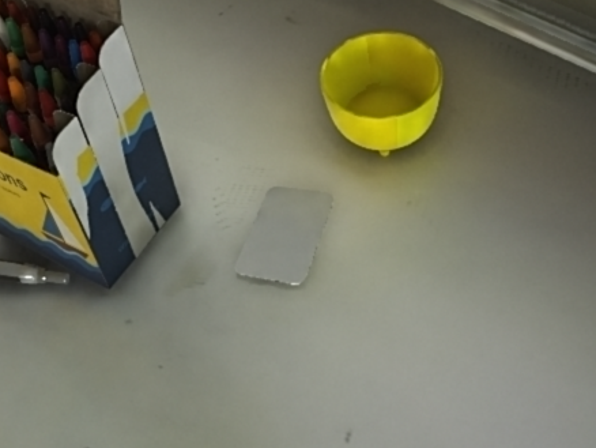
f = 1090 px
Query: The yellow cup @ (363, 74): how wide?
[a] 3.2 centimeters
[b] 5.8 centimeters
Result: b
